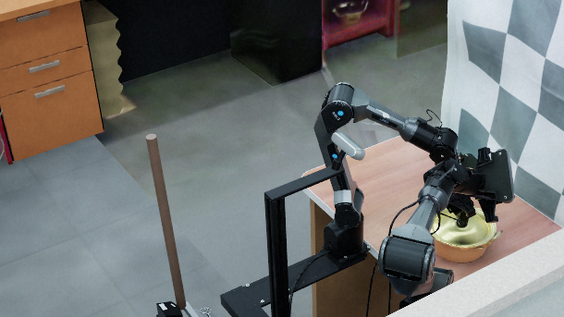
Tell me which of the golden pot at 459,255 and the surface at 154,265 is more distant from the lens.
The farther one is the surface at 154,265.
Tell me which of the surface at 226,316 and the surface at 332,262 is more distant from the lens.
The farther one is the surface at 226,316.
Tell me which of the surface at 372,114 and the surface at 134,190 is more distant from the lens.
The farther one is the surface at 134,190.
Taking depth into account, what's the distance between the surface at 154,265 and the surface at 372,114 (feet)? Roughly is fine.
approx 5 feet
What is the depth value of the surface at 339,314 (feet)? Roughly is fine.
That's 9 feet.
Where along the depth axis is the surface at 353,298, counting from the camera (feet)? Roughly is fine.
I'd estimate 9 feet.
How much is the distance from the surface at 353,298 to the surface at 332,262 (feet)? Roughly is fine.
~2 feet
